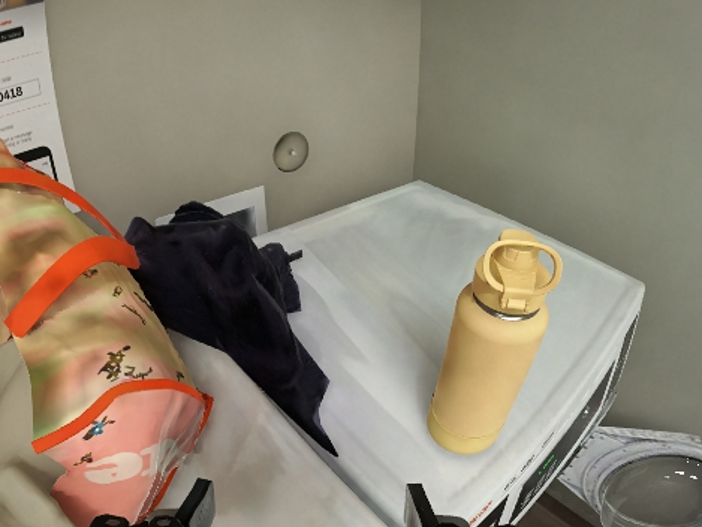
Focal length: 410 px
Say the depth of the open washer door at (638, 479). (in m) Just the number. 0.771
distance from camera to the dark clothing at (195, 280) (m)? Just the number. 0.533
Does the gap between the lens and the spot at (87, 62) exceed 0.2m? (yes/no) Yes
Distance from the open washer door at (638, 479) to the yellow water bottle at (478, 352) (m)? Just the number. 0.900
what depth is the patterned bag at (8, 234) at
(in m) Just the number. 0.334
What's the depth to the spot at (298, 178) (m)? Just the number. 1.022
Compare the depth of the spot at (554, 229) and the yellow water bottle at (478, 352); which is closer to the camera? yellow water bottle at (478, 352)
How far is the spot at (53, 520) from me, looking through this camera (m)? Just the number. 0.183
